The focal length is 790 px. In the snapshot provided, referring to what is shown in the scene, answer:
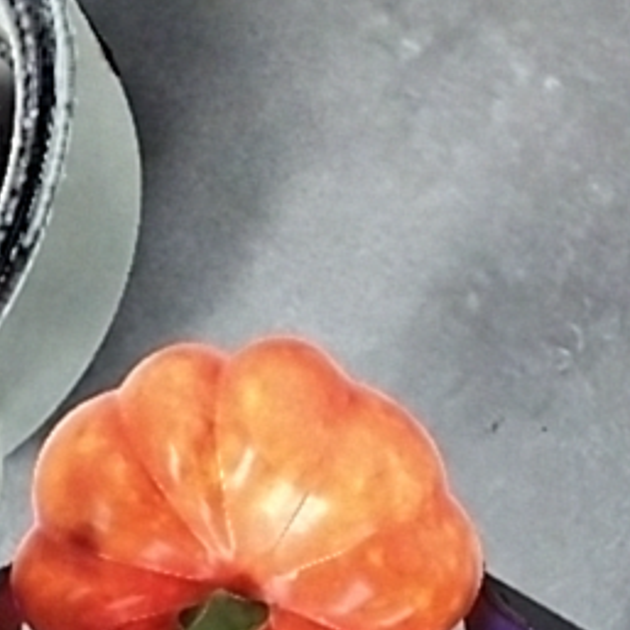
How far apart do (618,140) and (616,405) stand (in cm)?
12.6

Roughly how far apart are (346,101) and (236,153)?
0.06 metres

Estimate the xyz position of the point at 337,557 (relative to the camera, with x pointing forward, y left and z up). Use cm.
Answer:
(10.8, -0.4, -3.4)

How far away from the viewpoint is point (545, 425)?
33.5 centimetres

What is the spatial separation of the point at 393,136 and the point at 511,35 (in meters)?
0.08

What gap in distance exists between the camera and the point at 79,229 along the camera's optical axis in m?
0.23

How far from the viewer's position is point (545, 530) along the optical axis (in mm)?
328

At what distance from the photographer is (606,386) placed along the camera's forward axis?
1.114 ft

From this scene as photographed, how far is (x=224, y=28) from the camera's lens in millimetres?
351

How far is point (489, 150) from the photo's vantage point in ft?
1.15

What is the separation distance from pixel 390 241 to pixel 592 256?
0.309 ft

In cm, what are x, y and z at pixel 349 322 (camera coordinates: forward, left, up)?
(33.4, -1.5, -0.3)

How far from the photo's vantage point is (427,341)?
336 mm

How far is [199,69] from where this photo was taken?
0.35 meters

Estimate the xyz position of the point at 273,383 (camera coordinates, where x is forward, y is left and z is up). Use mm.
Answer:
(110, 6, -10)

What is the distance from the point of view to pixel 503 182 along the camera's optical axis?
0.35 meters
